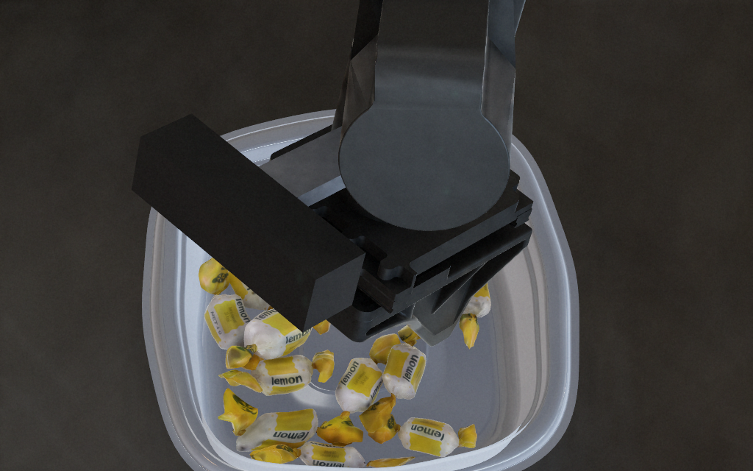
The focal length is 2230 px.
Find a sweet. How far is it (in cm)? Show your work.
Location: (407, 366)
Opposite edges: (382, 376), (416, 391)
Apparent span = sqrt((416 - 382)^2 + (391 - 376)^2) = 37 px
Physical span: about 1.7 cm
Distance = focal length * physical span / apparent span = 2230 * 1.7 / 37 = 102.5 cm
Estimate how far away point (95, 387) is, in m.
0.962
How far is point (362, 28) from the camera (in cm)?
76.1
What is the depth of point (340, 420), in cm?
94.3
